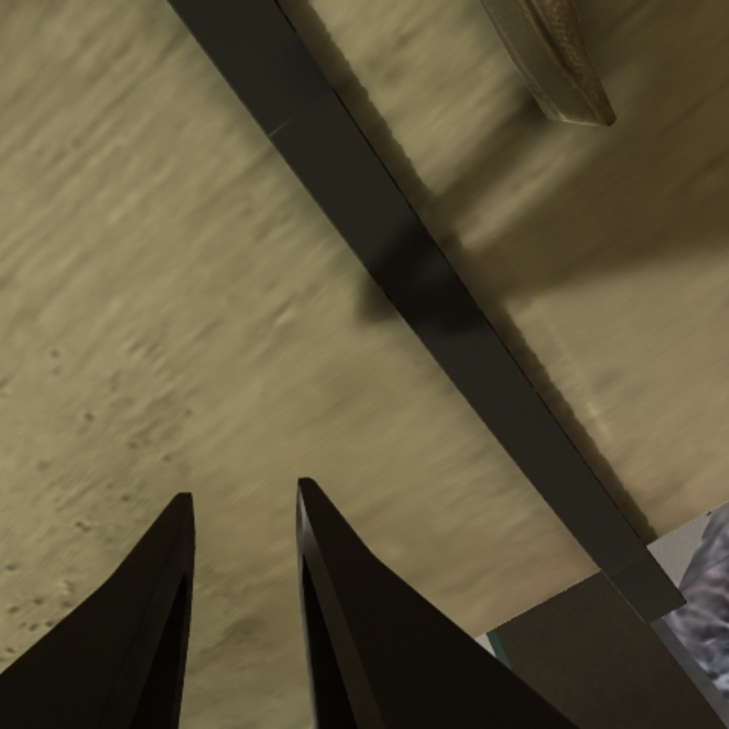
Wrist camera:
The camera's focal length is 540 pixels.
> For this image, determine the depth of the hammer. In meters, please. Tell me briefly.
Depth: 0.094 meters.
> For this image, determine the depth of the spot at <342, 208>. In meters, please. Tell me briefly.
Depth: 0.123 meters.
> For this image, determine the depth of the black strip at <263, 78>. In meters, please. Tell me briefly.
Depth: 0.110 meters.
